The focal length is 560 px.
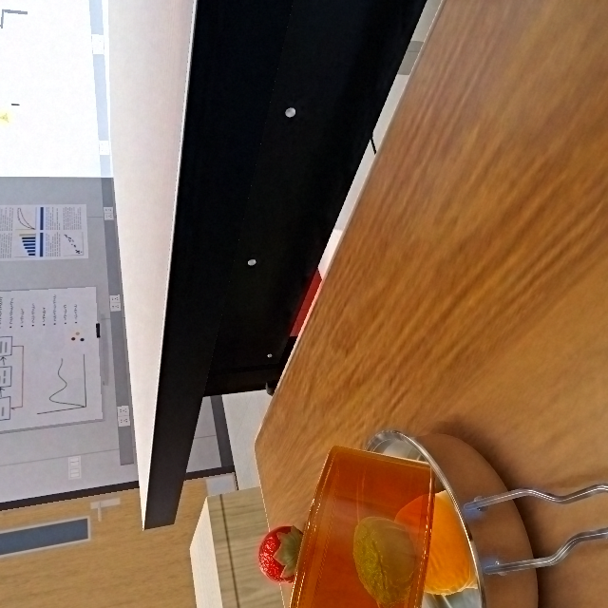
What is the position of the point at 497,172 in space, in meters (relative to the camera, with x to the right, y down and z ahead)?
(0.068, -0.047, 0.198)

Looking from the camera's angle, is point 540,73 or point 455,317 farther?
point 455,317

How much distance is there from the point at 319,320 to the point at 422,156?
0.519 feet

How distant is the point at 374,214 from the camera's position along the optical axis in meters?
0.290

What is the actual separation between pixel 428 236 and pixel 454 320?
0.040 meters

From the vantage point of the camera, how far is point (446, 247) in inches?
9.08

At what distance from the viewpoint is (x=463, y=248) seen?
0.220 metres

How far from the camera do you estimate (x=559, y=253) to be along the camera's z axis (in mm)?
173

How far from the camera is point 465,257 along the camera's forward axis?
0.718 ft

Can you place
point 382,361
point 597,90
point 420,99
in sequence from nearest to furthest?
point 597,90, point 420,99, point 382,361

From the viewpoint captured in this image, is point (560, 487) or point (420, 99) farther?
point (420, 99)

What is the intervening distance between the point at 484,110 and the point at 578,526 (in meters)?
0.143

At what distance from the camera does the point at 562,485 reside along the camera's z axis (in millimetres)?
178

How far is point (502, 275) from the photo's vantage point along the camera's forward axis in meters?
0.199

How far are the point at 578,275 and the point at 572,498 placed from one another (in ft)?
0.212

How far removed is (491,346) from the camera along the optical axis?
0.679 ft

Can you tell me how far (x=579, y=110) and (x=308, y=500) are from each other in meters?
0.342

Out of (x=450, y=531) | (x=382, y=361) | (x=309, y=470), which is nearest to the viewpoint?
(x=450, y=531)

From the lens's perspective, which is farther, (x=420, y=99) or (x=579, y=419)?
(x=420, y=99)

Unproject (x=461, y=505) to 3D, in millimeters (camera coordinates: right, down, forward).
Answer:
(53, 69, 190)

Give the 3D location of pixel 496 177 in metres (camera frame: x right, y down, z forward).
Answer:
(0.068, -0.045, 0.198)

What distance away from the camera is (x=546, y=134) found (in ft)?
0.574
